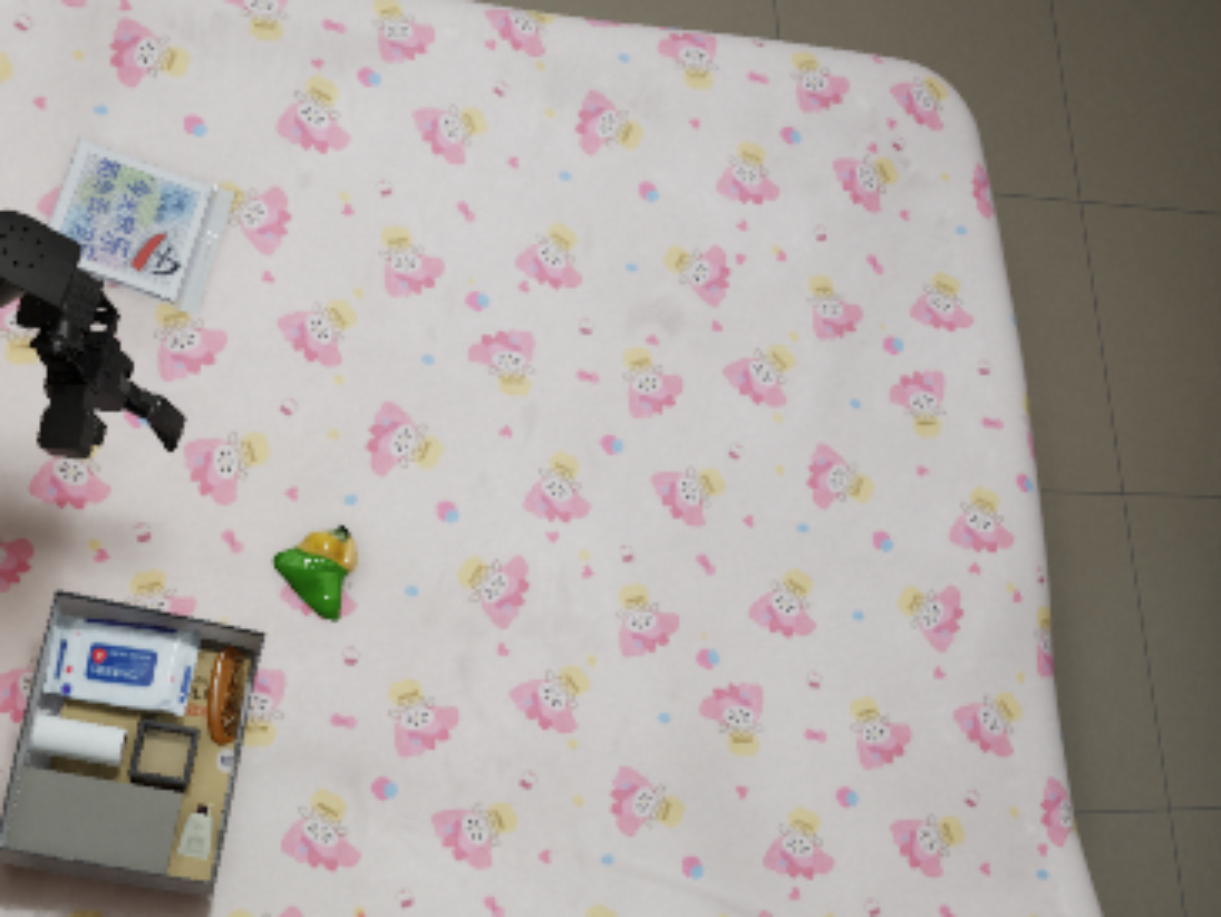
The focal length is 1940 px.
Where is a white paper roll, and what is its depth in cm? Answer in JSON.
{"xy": [98, 737], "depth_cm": 223.5}
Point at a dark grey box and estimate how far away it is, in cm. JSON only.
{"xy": [219, 634], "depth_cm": 231.8}
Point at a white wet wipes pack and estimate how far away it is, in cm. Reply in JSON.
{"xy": [162, 657], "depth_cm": 228.8}
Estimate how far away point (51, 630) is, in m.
2.256
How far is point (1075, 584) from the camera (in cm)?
355.0
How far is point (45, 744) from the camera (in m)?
2.225
